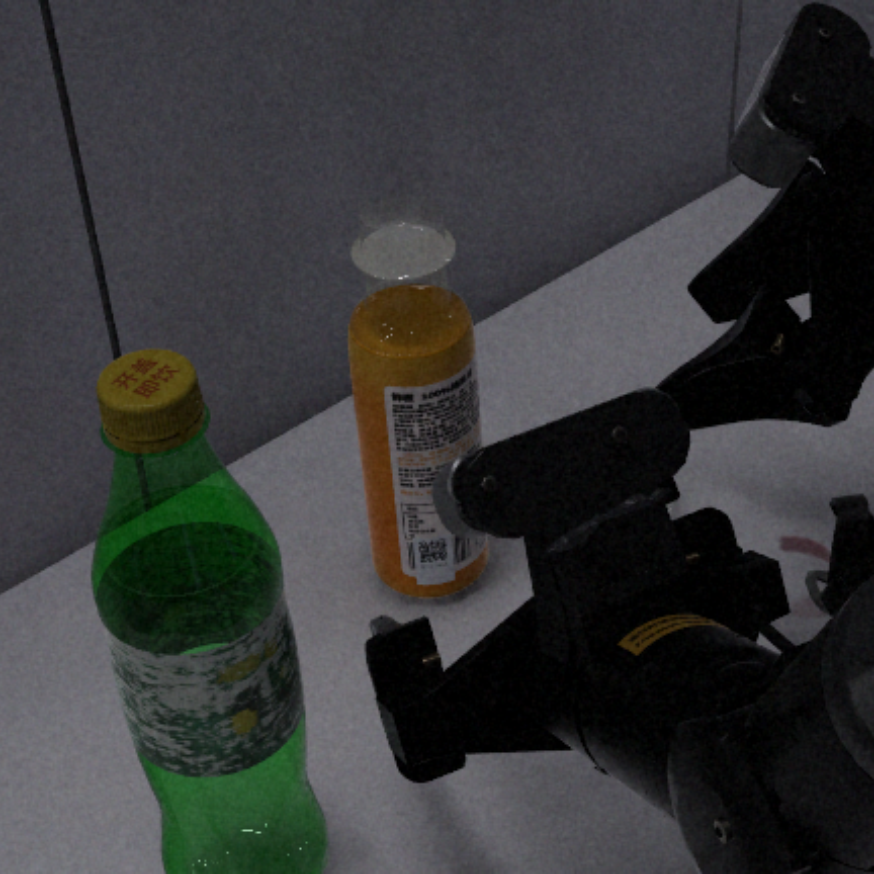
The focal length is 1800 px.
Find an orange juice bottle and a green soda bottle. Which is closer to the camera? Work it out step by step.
Orange juice bottle: at (427, 340), depth ≈ 70.6 cm
Green soda bottle: at (229, 624), depth ≈ 56.0 cm
Comparison: 56.0 < 70.6
Closer: green soda bottle
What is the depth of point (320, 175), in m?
0.833
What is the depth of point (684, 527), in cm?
62.9
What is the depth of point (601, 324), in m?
0.941
